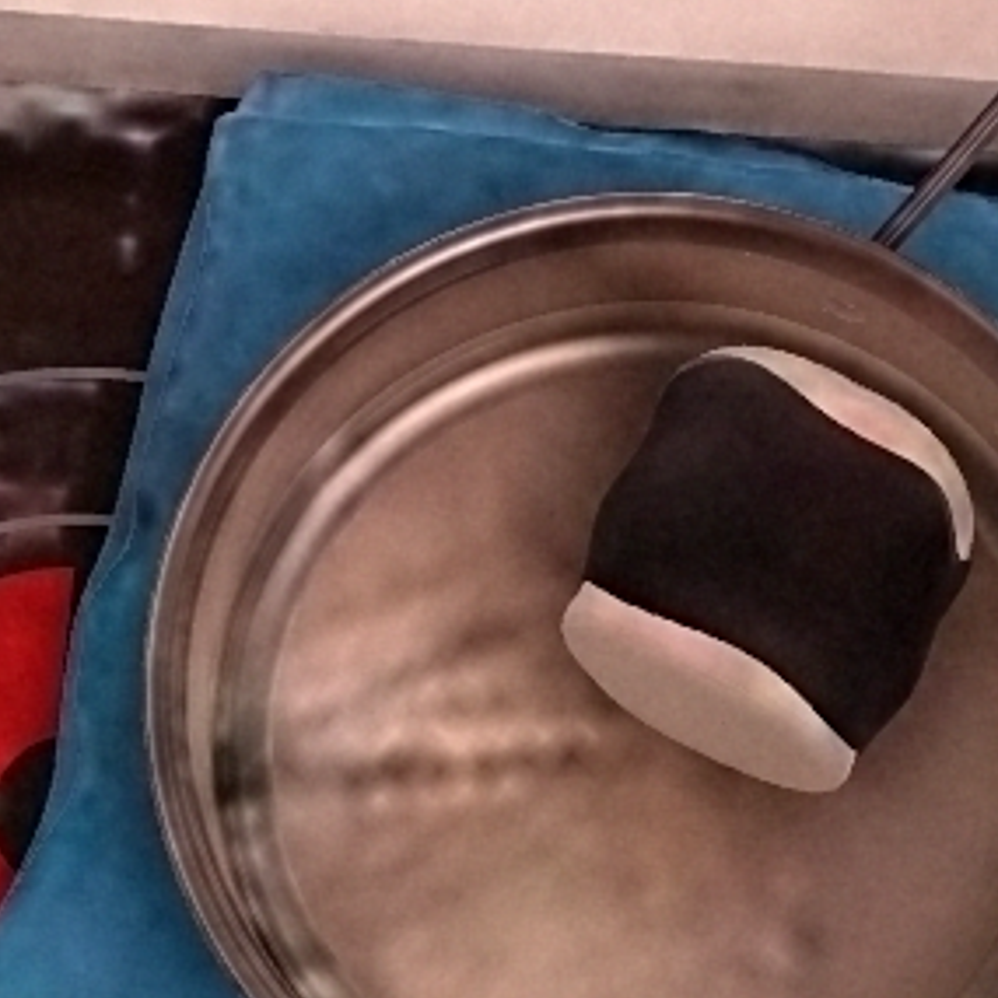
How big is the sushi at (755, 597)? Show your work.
Real size ≈ 3.9 cm
Edges: (683, 743), (862, 385)
Apparent size = √((862 − 683)² + (743 − 385)²) = 400 px
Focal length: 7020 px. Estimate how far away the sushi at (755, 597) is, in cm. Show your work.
Distance from the camera = focal length × real size / apparent size = 7020 × 3.9 / 400 = 68.4 cm
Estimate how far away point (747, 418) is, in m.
0.665
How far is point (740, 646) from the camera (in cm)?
65.9
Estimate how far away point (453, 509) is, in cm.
69.3
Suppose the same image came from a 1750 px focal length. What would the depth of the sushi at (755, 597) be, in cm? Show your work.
Distance from the camera = focal length × real size / apparent size = 1750 × 3.9 / 400 = 17.1 cm
